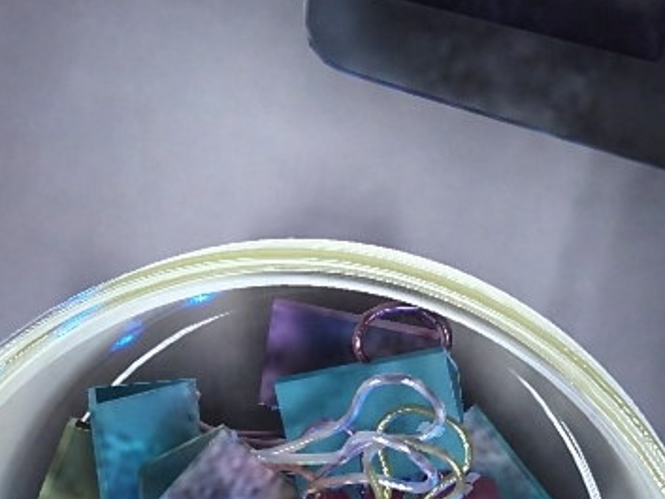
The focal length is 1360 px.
pixel x=302, y=392 range from camera (mm): 174
range to pixel x=341, y=403 (mm): 173
range pixel x=341, y=403 to pixel x=85, y=490 (mm): 37
pixel x=370, y=439 depth (mm): 157
measured depth of pixel x=479, y=464 (mm): 177
depth to pixel x=85, y=490 (mm): 182
spatial distance pixel x=370, y=439 to pixel x=302, y=392 (mm): 19
lens-to-pixel x=434, y=496 distance (mm): 171
